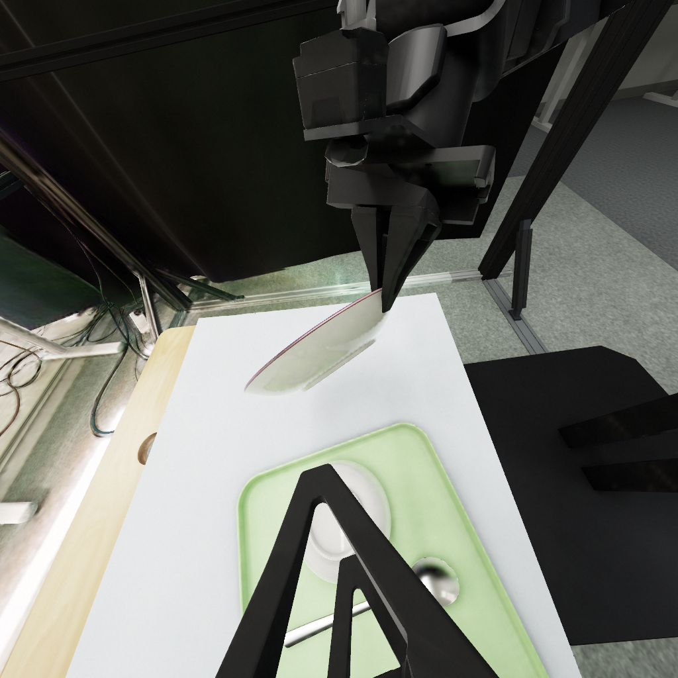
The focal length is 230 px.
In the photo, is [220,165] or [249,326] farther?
[220,165]

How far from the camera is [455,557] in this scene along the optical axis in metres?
0.247

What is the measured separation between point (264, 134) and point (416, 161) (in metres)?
1.217

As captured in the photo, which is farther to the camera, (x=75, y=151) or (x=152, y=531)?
(x=75, y=151)

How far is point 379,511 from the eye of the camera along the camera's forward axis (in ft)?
0.780

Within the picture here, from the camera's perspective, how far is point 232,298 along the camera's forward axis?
136.4 cm

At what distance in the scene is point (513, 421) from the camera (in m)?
0.656

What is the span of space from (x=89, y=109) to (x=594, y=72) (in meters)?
1.665

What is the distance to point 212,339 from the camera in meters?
0.454

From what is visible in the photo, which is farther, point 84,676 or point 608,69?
point 608,69

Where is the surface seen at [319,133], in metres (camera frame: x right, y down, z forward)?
(-0.007, -0.079, 0.087)

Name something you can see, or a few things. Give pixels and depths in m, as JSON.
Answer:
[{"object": "beige plate", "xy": [328, 354], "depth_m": 0.169}]

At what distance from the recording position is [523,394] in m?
0.693

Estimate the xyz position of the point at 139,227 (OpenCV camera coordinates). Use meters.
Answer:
(-1.128, -0.630, 1.279)

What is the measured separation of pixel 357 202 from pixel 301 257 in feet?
4.811

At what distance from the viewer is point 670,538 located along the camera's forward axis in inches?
19.55

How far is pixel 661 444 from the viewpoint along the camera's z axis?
588 mm

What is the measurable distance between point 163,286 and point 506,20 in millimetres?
1547
